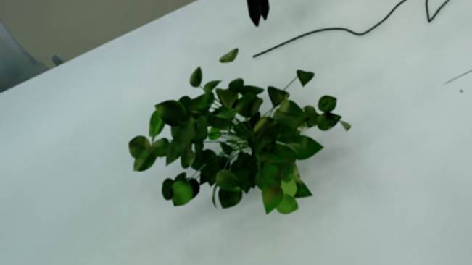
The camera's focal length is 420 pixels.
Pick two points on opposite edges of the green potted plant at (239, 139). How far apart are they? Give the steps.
Actual span ≈ 36.4 cm
Edges: (134, 136), (319, 143)
Span in the image = √((319 - 134)² + (143 - 136)²) = 185 px
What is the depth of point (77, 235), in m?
0.993
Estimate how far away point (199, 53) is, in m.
1.146
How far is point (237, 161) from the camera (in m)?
0.792
